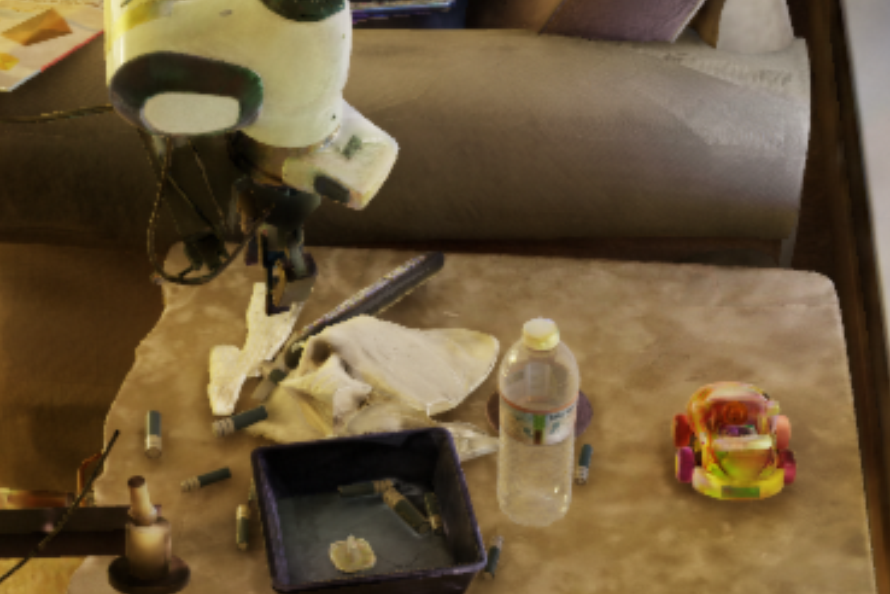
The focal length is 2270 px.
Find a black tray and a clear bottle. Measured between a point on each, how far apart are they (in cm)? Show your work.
Black tray: pixel (302, 488), depth ≈ 192.1 cm
Clear bottle: pixel (546, 433), depth ≈ 183.1 cm
Gap in the image plane ≈ 20.7 cm
Depth gap = 192.1 − 183.1 = 9.0 cm
Straight-line distance = √(gap in the image plane² + depth gap²) = √(20.7² + 9.0²) = 22.6 cm
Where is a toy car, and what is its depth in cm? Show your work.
Pixel: (744, 469)
Edges: (734, 382), (734, 499)
Size in pixels = 499 − 382 = 117 px
Real size ≈ 10.1 cm
Depth = focal length × real size / size in pixels = 2270 × 10.1 / 117 = 196.0 cm
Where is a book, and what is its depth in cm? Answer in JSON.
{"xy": [1, 44], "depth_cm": 227.4}
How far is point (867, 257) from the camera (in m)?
2.829
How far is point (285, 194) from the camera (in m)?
1.740
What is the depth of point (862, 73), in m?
2.587
